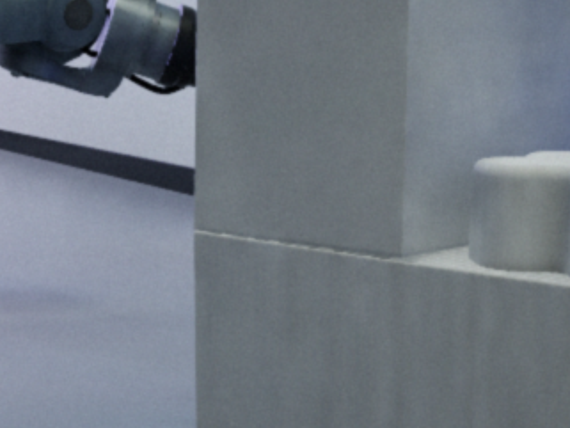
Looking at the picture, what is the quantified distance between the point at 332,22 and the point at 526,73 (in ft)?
0.44

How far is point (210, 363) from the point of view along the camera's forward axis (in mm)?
798

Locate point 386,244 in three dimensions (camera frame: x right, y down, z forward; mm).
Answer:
(53, 16, 709)

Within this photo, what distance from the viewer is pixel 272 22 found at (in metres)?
0.75

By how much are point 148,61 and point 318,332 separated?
1.326 ft

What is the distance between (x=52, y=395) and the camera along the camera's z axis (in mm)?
1550

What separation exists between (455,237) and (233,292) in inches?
5.27

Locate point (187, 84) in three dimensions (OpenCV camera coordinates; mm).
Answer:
(-81, -107, 1096)

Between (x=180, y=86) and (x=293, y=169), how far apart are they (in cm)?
37.6

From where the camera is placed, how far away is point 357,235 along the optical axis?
721 millimetres

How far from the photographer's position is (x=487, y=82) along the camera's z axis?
2.469 feet

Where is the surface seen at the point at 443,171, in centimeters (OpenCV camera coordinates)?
(8.5, -2.3, 72.6)

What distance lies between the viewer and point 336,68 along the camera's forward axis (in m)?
0.72

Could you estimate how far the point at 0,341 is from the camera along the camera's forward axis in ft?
5.96

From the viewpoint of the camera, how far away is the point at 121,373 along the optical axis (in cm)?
165.6

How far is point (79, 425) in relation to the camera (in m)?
1.43
